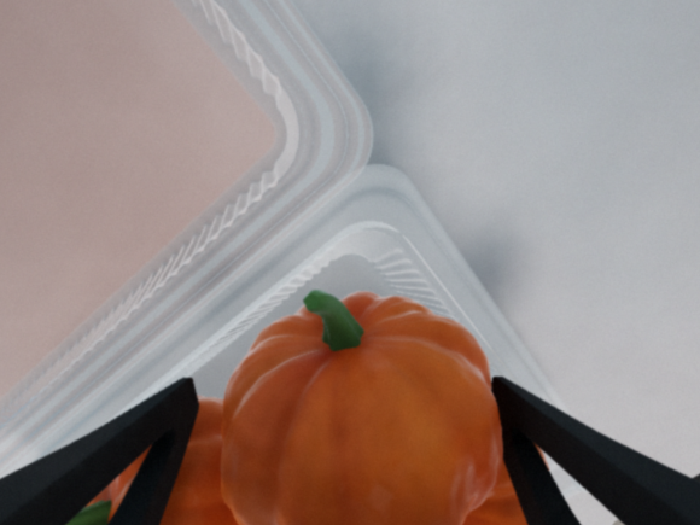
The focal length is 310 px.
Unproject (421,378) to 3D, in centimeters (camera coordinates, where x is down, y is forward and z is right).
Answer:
(2.9, 7.8, 1.8)

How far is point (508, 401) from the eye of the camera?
0.093 meters

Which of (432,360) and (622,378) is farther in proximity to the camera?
(622,378)

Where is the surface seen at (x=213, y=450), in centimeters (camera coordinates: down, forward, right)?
(6.6, 10.6, -4.8)

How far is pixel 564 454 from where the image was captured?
0.235 ft

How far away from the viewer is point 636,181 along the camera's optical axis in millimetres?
140

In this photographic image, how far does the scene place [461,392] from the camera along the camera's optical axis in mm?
77

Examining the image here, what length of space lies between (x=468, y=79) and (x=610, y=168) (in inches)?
3.03

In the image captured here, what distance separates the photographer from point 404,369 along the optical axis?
80 millimetres

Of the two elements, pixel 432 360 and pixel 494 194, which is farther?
pixel 494 194

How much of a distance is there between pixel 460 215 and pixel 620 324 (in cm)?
12.3

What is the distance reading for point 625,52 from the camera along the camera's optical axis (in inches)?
4.61

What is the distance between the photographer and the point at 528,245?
14.6cm

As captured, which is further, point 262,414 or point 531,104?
point 531,104

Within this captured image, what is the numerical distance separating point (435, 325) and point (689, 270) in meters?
0.168

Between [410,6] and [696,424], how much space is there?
1.073ft

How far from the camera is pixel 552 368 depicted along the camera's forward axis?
0.183 meters
